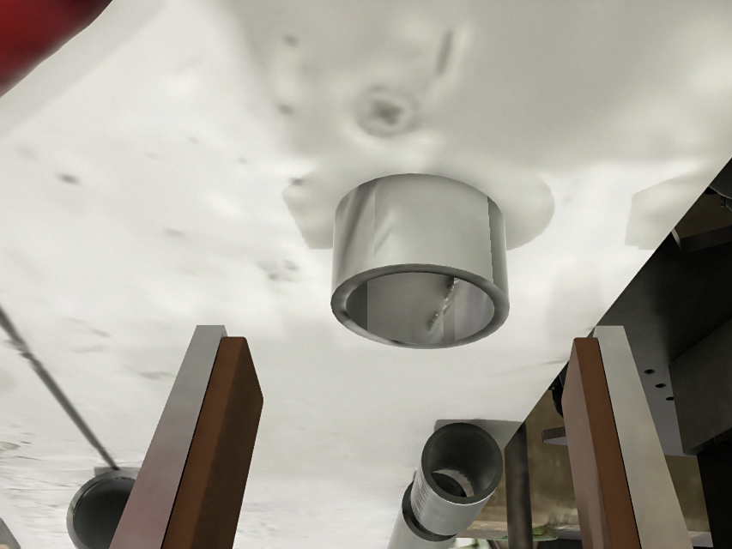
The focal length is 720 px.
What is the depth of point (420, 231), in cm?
9.5
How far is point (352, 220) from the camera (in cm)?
10.1
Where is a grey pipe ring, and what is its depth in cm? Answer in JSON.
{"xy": [454, 281], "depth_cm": 11.8}
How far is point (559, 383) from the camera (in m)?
0.578
